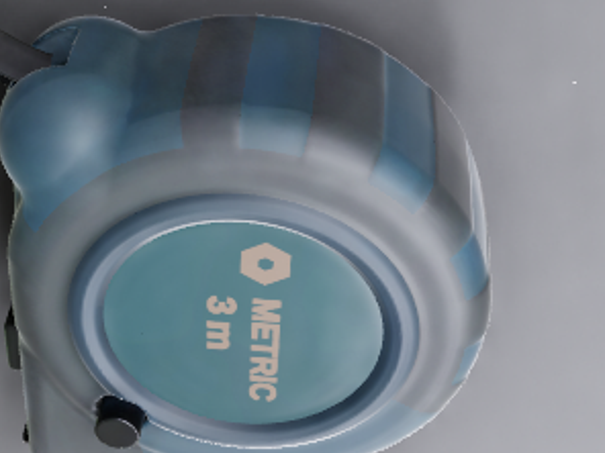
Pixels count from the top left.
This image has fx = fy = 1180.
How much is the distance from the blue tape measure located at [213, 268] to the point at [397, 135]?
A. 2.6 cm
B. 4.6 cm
A. 2.6 cm
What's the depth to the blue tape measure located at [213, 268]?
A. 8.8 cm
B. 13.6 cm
B. 13.6 cm
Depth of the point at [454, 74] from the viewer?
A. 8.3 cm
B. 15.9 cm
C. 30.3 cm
B. 15.9 cm
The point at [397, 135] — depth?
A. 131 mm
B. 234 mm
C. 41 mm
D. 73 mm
A. 131 mm
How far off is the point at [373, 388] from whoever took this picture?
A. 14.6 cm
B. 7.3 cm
A. 14.6 cm
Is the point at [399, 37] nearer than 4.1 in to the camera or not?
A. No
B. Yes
A. No
